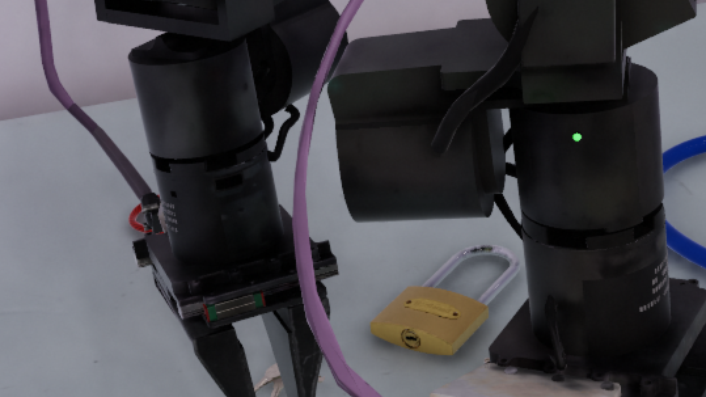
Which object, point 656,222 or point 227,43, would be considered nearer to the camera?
point 656,222

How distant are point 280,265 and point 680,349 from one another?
23.1 centimetres

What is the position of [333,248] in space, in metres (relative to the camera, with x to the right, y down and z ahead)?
(-0.013, 0.033, 1.004)

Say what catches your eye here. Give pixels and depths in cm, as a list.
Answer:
- brass padlock [425, 329]: 87.6 cm

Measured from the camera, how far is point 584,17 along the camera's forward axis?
49.6 centimetres

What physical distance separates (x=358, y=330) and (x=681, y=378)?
0.35 m

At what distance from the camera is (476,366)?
2.842 feet

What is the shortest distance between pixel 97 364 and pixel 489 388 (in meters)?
0.41

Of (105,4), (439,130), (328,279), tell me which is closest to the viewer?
(439,130)

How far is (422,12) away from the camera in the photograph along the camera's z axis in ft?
4.28

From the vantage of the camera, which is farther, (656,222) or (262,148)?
(262,148)

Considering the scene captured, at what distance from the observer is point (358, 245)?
1.00 m

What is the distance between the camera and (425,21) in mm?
1309

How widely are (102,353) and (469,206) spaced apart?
0.41 meters

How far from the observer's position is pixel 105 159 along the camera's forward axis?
1.16m

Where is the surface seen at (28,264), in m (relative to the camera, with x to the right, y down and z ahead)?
(-0.218, 0.044, 1.026)

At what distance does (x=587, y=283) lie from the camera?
0.57 metres

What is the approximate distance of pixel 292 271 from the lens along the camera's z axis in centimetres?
73.4
